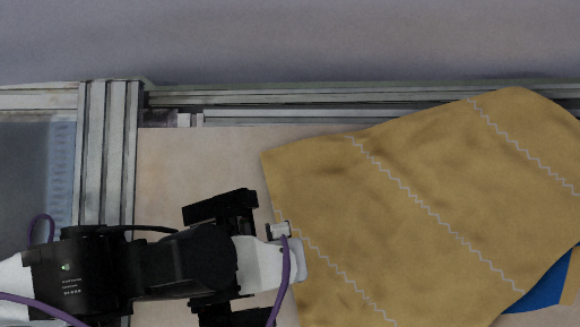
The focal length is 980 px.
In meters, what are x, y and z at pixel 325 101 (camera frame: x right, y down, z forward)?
(0.046, -0.086, 1.371)

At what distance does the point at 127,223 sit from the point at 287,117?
265mm

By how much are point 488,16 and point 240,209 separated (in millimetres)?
350

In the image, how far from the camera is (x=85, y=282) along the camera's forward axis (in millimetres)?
837

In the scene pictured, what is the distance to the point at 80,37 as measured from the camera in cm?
117.3

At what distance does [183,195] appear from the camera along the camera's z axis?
1.329 m

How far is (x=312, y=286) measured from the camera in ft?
4.197

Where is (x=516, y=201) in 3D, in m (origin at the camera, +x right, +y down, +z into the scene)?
(0.279, 0.049, 1.259)

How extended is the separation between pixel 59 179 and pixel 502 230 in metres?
0.600

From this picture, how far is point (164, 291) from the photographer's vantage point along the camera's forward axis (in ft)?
2.868

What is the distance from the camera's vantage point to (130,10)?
3.522 feet

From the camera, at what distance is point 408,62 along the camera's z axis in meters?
1.288

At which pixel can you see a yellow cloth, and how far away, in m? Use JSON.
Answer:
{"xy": [461, 180], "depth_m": 1.270}

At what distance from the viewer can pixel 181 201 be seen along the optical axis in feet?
4.355
